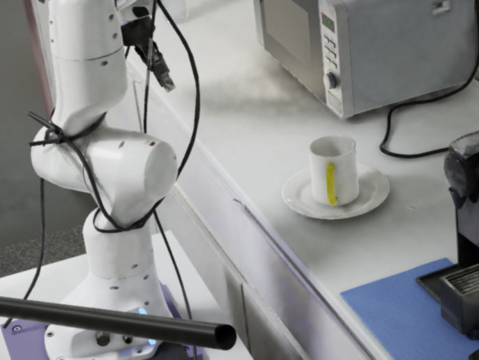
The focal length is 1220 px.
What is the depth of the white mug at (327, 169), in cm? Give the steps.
Physical size ~ 8.0 cm
Opposite edges: (311, 171), (357, 168)
Apparent size = sqrt((357 - 311)**2 + (171 - 168)**2) = 46 px
Depth = focal length * physical size / apparent size = 1220 * 8.0 / 46 = 212.2 cm
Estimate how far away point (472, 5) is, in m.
2.357
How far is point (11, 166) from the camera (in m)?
4.270
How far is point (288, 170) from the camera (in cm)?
225.7
